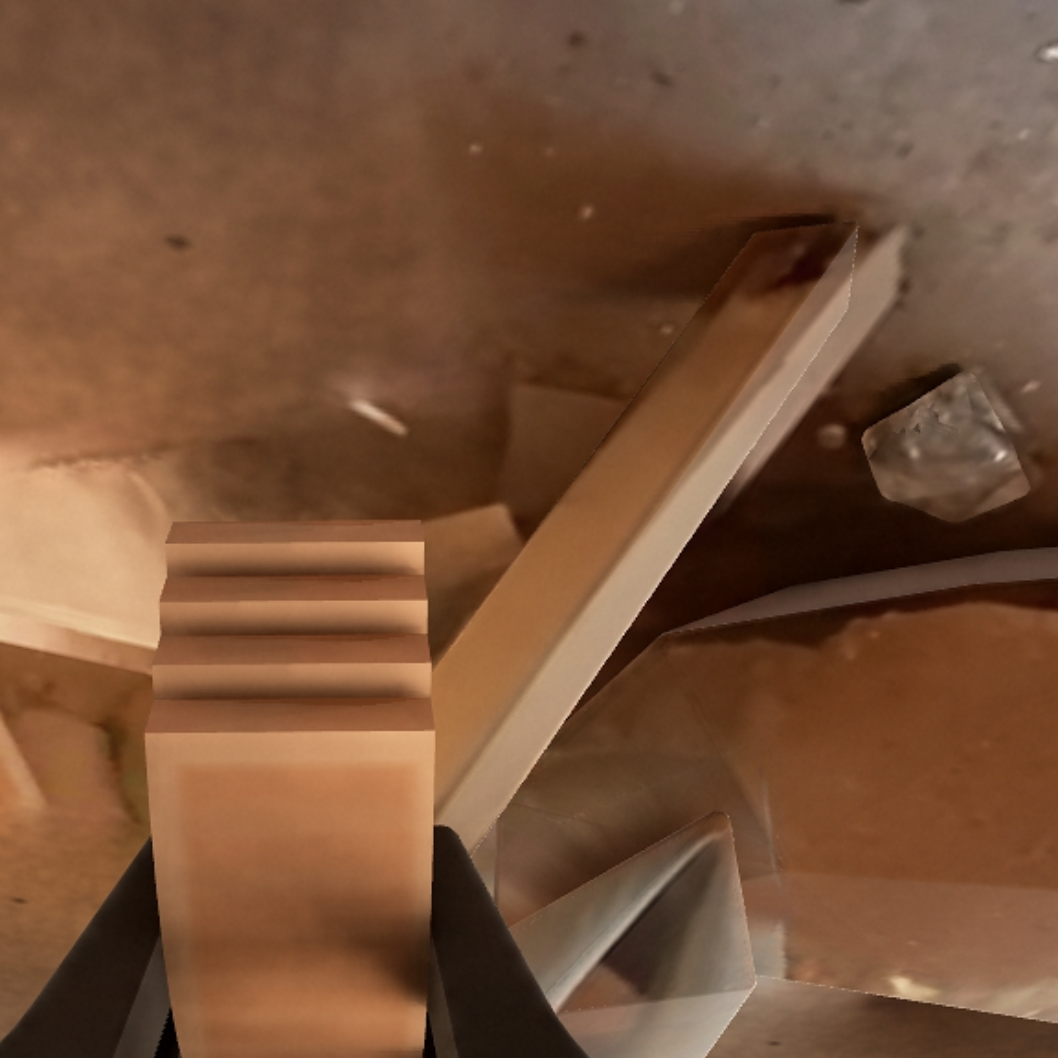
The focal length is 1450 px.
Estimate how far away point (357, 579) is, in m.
0.118
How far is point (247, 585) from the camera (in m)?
0.117
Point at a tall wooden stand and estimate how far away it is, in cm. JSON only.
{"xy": [634, 540], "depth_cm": 57.1}
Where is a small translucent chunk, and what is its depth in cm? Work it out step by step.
Position in the image: (952, 456)
Edges: (882, 495), (1002, 428)
Span in pixels = √((1002 − 882)² + (495 − 428)²) = 137 px
Physical span ≈ 6.6 cm
Distance = focal length × physical span / span in pixels = 1450 × 6.6 / 137 = 69.9 cm
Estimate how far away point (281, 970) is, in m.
0.116
